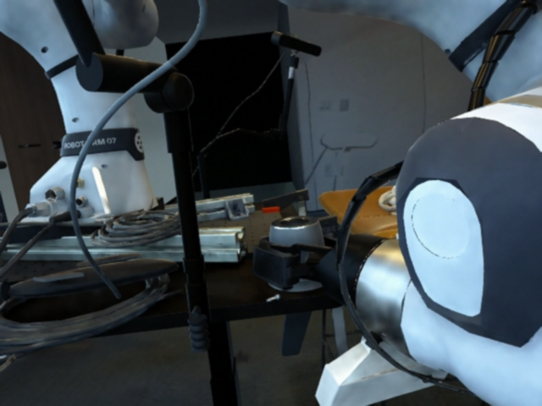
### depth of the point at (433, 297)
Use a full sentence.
The z-distance from the camera to the point at (433, 297) is 19.6 cm.

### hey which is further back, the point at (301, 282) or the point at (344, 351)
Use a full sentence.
Of the point at (301, 282) and the point at (344, 351), the camera is farther from the point at (344, 351).

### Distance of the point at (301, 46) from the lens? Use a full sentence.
As far as I can tell, the point at (301, 46) is 102.5 cm from the camera.

